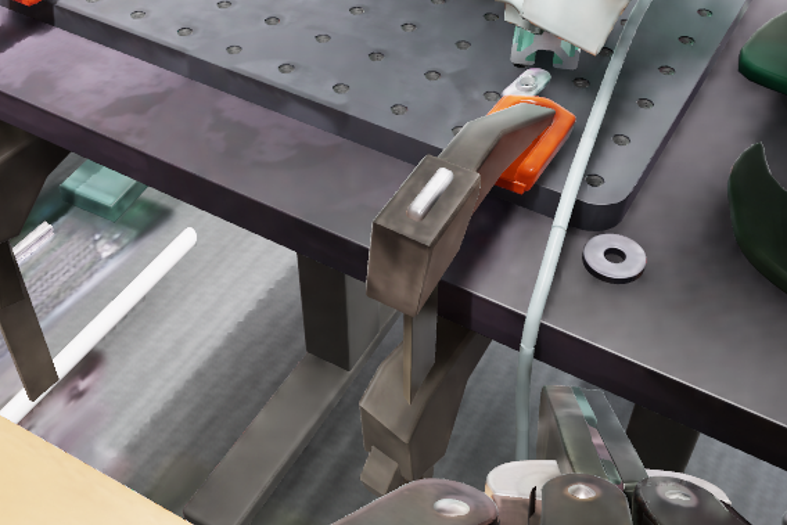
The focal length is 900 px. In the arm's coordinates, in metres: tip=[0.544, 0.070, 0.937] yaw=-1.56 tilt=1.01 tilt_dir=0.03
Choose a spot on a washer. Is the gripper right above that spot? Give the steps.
Washer: pixel (597, 254)
Where the gripper would land: below the picture
Error right in the picture ≈ 0.029 m
Error up in the picture ≈ 0.109 m
Picture right, in the arm's axes = (cos(yaw), sin(yaw)) = (cos(-1.56), sin(-1.56)) = (0.011, -1.000)
Picture up, in the arm's axes = (-sin(yaw), cos(yaw)) = (1.000, 0.011)
Move = error right × picture right + error up × picture up = 0.029 × (0.011, -1.000) + 0.109 × (1.000, 0.011) = (0.109, -0.028) m
New position = tip + move = (0.544, 0.070) + (0.109, -0.028) = (0.653, 0.042) m
Distance to move = √(0.109² + (-0.028)²) = 0.113 m
Lined up (within 0.02 m)? 0.113 ≥ 0.02, so no
